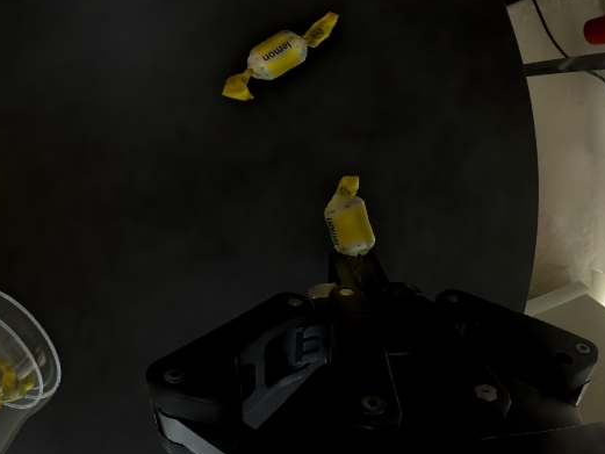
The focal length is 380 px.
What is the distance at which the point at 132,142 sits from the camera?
17.3 cm

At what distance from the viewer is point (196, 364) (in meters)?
0.086

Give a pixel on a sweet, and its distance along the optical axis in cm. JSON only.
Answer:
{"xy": [344, 206], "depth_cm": 15.2}

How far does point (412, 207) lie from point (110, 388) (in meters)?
0.220

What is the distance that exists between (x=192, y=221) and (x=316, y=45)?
10.4 centimetres

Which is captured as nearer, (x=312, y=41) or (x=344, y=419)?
(x=344, y=419)

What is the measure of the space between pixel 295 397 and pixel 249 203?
0.389ft

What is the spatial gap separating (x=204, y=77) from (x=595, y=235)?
1.351 metres

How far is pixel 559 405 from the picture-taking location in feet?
0.235

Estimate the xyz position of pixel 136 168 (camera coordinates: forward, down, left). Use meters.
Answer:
(0.178, -0.029, 0.083)

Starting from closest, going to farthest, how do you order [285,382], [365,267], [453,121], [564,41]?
[285,382], [365,267], [453,121], [564,41]

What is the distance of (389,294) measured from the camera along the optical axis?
0.409ft

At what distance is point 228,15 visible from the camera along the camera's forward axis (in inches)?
6.23

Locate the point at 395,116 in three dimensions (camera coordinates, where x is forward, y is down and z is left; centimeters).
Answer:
(17.7, -5.3, -4.5)

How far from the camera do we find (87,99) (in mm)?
165

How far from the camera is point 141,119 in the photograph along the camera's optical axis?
0.559 feet

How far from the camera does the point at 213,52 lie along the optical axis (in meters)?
0.163

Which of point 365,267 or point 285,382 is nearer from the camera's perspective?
point 285,382
